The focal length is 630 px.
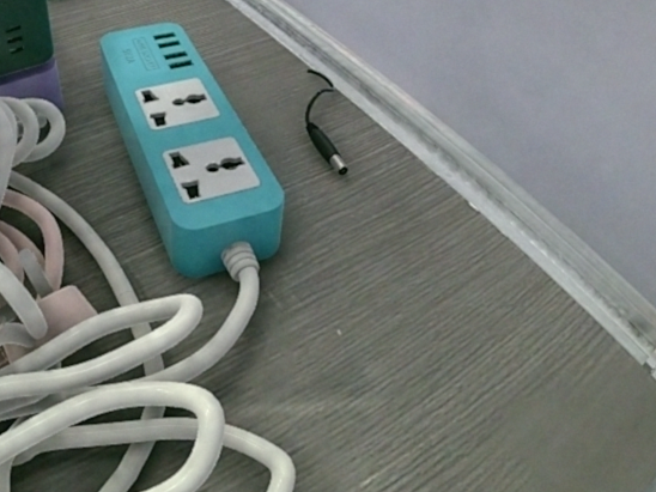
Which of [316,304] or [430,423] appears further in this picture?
[316,304]

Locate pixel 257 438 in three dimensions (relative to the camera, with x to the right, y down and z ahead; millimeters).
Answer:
(-22, 63, 197)

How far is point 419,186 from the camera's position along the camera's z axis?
1.043 feet

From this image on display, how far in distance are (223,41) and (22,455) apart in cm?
28.7

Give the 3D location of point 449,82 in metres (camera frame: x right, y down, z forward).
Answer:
(0.086, -0.112, 0.421)

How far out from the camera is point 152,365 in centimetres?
22.3

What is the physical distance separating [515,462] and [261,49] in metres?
0.28

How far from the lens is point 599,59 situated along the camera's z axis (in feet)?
1.05

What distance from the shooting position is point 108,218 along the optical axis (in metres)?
0.28

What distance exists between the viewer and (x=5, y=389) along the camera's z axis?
168 millimetres

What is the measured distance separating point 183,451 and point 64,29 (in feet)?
0.99

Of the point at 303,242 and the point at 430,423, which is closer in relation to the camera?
the point at 430,423

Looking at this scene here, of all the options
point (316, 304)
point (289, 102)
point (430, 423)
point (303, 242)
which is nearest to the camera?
point (430, 423)

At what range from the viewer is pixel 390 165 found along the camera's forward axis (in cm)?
32.5

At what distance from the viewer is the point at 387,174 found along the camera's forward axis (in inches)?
12.62

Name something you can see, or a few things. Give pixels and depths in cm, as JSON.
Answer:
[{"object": "turquoise power strip", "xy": [184, 187], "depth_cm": 25.6}]

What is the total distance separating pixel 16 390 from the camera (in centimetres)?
16.9

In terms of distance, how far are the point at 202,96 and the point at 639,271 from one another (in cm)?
27.7
